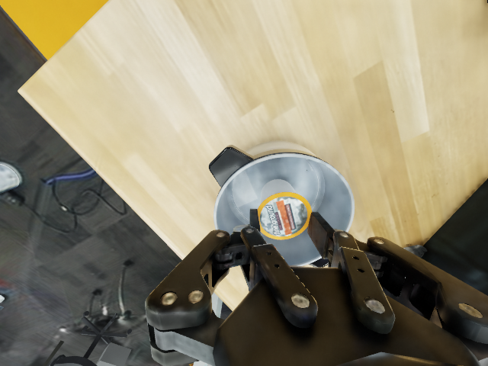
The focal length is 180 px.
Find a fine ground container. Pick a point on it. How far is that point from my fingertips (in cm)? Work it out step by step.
Where the fingertips would meet: pixel (282, 219), depth ≈ 16.5 cm
Fine ground container: pixel (281, 205), depth ≈ 15.3 cm
Forward = object depth − fingertip depth = 15.3 − 16.5 = -1.2 cm
Right of the fingertips ≈ -0.3 cm
Down from the fingertips ≈ -1.4 cm
Total distance = √(forward² + right² + down²) = √((-1.2)² + (-0.3)² + (-1.4)²) = 1.9 cm
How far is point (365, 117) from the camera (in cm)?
17.8
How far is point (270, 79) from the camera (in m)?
0.166
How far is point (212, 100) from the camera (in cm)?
17.5
